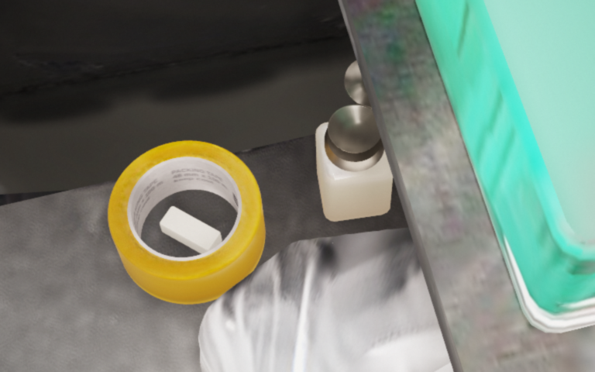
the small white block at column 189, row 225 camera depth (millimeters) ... 888
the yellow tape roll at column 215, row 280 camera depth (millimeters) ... 847
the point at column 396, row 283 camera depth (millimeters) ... 773
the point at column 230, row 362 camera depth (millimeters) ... 762
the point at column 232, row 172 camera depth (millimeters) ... 868
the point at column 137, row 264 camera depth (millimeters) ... 839
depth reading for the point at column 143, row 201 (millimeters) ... 889
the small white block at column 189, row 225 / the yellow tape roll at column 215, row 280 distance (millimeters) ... 59
